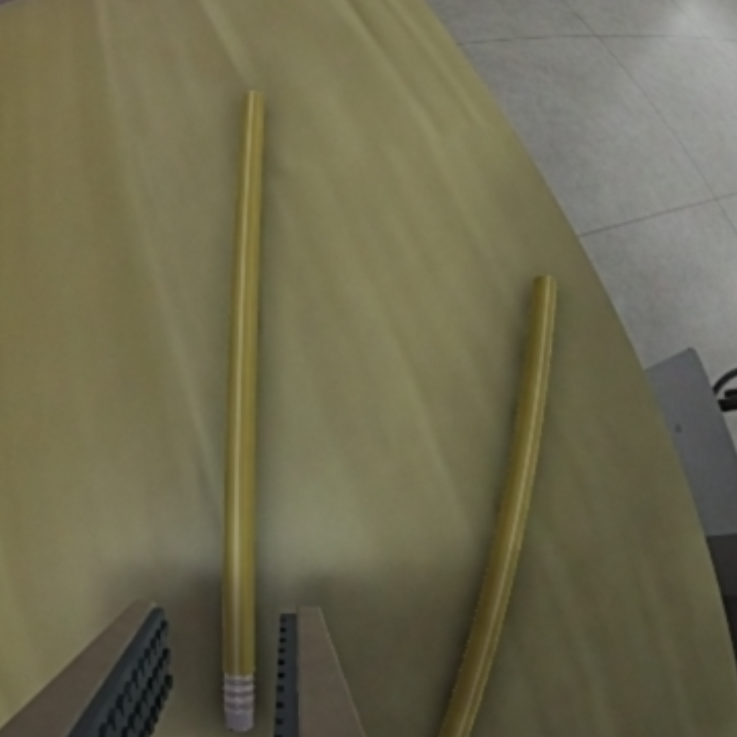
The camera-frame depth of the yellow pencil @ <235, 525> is 12.4 cm.
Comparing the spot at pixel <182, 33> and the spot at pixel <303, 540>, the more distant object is the spot at pixel <182, 33>.
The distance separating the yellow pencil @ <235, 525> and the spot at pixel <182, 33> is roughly 18.0 cm.
